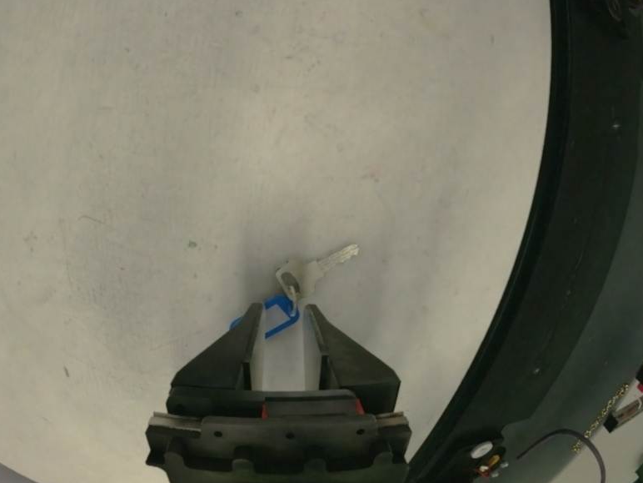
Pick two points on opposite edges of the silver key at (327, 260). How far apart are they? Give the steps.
Actual span ~ 5.0 cm
Edge pixels: (282, 288), (356, 243)
Span in pixels = sqrt((356 - 282)**2 + (288 - 243)**2) = 87 px
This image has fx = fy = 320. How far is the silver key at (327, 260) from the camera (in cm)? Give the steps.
Depth = focal length * actual span / span in pixels = 320 * 5.0 / 87 = 18.4 cm
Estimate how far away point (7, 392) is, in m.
0.245
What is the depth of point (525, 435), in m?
0.267
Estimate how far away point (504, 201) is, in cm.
16.8
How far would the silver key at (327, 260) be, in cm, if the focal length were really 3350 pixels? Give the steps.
Depth = focal length * actual span / span in pixels = 3350 * 5.0 / 87 = 192.5 cm
